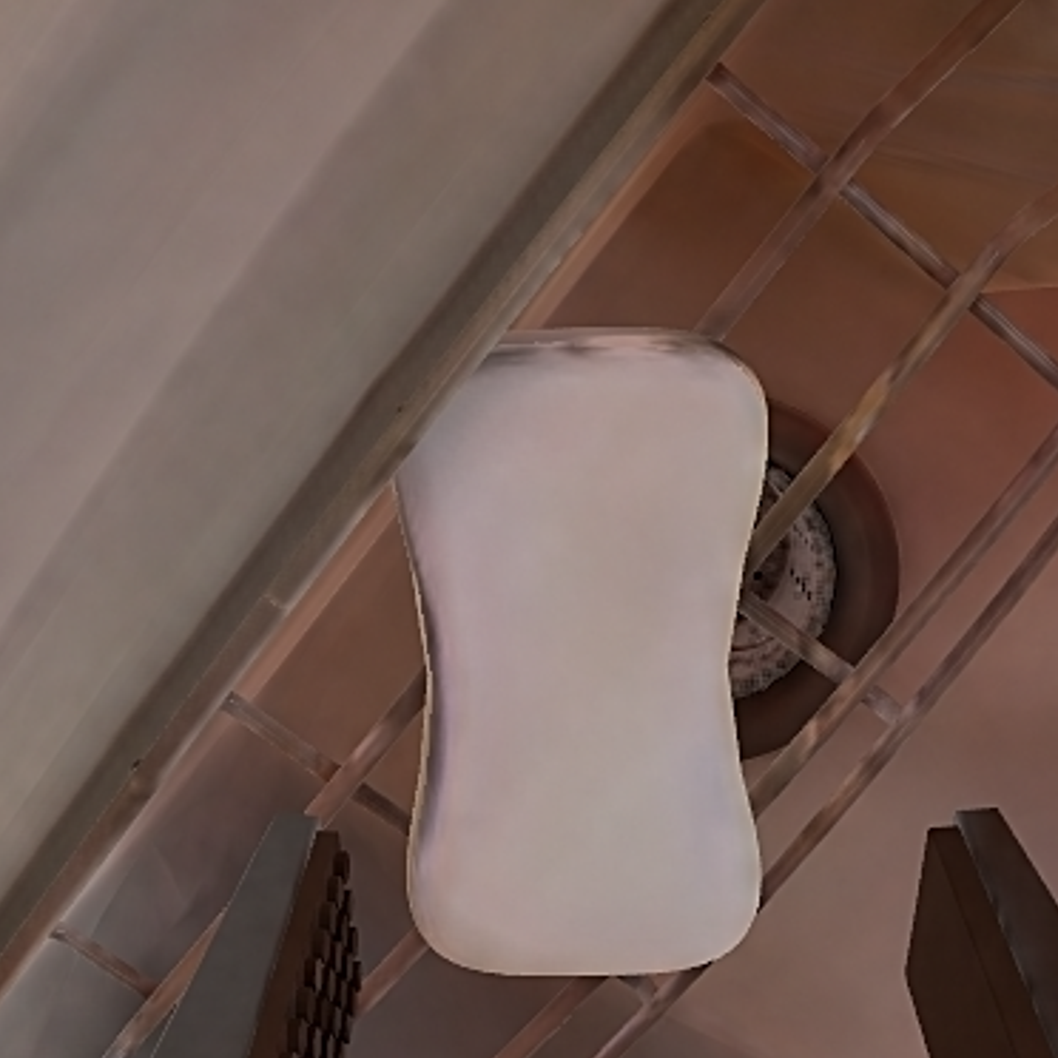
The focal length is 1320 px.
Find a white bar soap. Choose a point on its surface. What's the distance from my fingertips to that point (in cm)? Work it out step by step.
Where the fingertips would meet: pixel (637, 886), depth: about 12.7 cm
White bar soap: pixel (575, 621), depth: about 16.3 cm
Forward = object depth - fingertip depth = 16.3 - 12.7 = 3.6 cm
Right of the fingertips: about -0.7 cm
Down from the fingertips: about -2.1 cm
Straight-line distance = sqrt(forward^2 + right^2 + down^2) = sqrt(3.6^2 + (-0.7)^2 + (-2.1)^2) = 4.2 cm
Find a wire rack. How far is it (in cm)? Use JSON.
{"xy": [601, 177], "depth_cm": 14.4}
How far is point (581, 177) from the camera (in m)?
0.145
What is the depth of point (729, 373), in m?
0.163
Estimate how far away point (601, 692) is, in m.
0.165
